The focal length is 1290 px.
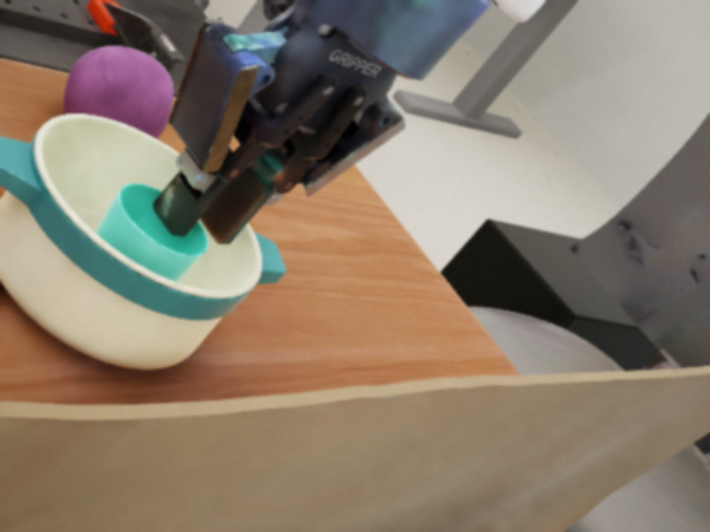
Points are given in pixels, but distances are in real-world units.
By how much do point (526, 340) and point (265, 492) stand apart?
1271mm

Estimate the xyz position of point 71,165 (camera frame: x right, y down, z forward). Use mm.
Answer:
(-144, -51, 654)

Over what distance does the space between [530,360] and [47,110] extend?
97.6cm

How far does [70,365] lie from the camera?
1.909ft

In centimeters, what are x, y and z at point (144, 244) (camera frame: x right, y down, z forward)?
(-9.3, -0.9, 56.9)

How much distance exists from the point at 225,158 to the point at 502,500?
0.224 metres

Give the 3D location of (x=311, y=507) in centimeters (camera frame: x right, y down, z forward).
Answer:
(-1.6, 8.8, 46.8)

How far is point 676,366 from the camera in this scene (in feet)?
5.835

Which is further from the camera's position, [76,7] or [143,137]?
[76,7]

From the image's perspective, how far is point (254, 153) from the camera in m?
0.574

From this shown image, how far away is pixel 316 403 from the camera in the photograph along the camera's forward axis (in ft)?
1.199

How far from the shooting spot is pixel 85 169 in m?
0.661

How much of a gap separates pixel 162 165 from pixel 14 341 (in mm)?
142

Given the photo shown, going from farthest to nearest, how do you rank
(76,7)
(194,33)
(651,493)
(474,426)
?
(651,493) → (194,33) → (76,7) → (474,426)

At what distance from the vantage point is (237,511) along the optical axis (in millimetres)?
423

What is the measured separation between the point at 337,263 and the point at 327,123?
256 millimetres

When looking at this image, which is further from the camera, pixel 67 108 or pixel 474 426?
pixel 67 108

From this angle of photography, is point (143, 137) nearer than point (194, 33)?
Yes

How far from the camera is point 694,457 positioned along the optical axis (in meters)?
1.747

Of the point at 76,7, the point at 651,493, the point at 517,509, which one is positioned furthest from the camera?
the point at 651,493

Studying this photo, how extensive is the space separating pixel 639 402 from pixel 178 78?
548 mm

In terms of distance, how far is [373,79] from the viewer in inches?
23.26

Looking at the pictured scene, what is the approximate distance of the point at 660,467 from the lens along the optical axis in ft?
5.254
